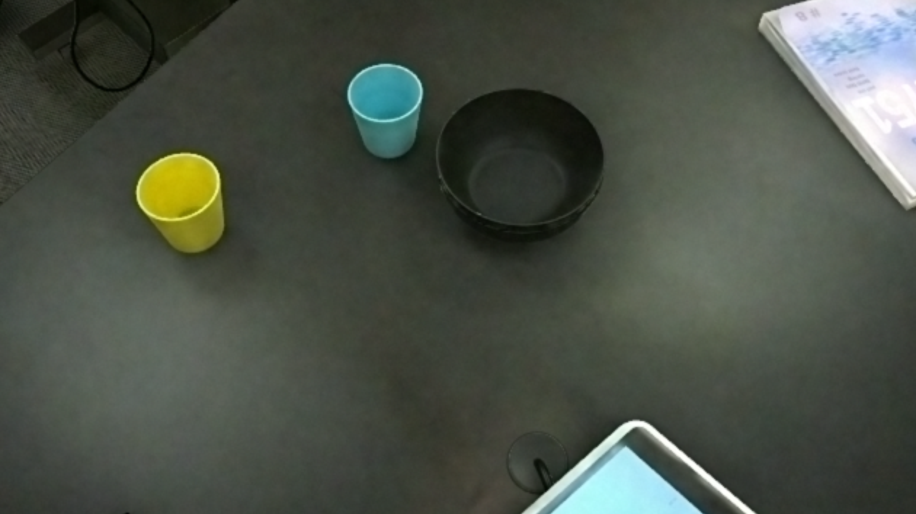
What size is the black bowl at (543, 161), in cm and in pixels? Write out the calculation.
Physical size ≈ 17.3 cm
Edges: (436, 158), (606, 158)
Size in the image = 606 - 436 = 170 px
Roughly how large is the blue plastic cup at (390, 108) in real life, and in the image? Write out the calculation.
Physical size ≈ 10.1 cm
Edges: (374, 65), (406, 152)
Size in the image = √((406 - 374)² + (152 - 65)²) = 93 px
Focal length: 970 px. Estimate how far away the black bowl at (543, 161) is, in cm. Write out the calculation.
Depth = focal length × physical size / size in the image = 970 × 17.3 / 170 = 98.7 cm
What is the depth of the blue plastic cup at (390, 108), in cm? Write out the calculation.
Depth = focal length × physical size / size in the image = 970 × 10.1 / 93 = 105.3 cm
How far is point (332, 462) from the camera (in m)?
0.86
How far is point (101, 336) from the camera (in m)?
0.92
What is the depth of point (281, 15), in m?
1.19
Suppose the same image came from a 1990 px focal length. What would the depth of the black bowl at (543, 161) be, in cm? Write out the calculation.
Depth = focal length × physical size / size in the image = 1990 × 17.3 / 170 = 202.5 cm
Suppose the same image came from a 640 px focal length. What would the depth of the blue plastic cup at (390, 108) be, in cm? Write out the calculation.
Depth = focal length × physical size / size in the image = 640 × 10.1 / 93 = 69.5 cm
